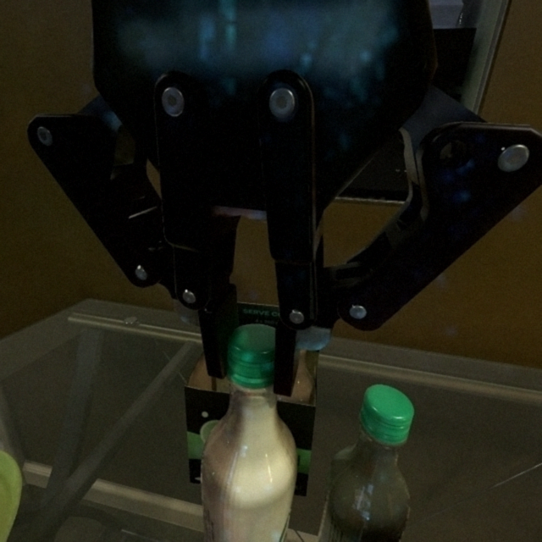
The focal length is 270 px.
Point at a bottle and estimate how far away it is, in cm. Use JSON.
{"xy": [263, 478], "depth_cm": 11.5}
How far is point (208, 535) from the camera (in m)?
0.130
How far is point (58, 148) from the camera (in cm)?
7.8
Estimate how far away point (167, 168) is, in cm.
6.8
